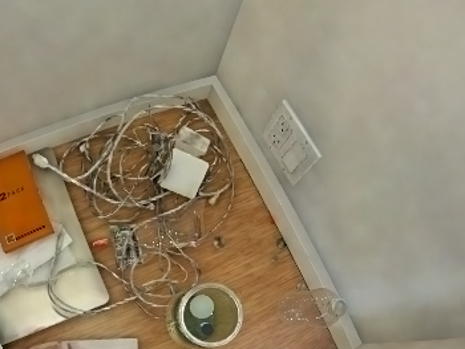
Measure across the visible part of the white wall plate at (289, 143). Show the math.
Physical size ≈ 10.9 cm
Endpoints: (272, 115), (307, 171)
Size in the image = √((307 - 272)² + (171 - 115)²) = 66 px
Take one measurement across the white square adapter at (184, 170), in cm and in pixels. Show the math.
Physical size ≈ 7.2 cm
Endpoints: (175, 192), (192, 155)
Size in the image = √((192 - 175)² + (192 - 155)²) = 41 px
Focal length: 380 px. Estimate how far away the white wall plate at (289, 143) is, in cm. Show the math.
Depth = focal length × physical size / size in the image = 380 × 10.9 / 66 = 62.8 cm
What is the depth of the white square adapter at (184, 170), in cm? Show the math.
Depth = focal length × physical size / size in the image = 380 × 7.2 / 41 = 66.7 cm
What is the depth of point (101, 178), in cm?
68.7
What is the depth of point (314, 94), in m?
0.504
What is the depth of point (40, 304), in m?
0.580
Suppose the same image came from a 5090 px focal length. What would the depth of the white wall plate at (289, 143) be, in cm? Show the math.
Depth = focal length × physical size / size in the image = 5090 × 10.9 / 66 = 840.6 cm
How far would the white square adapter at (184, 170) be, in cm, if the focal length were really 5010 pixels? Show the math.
Depth = focal length × physical size / size in the image = 5010 × 7.2 / 41 = 879.8 cm
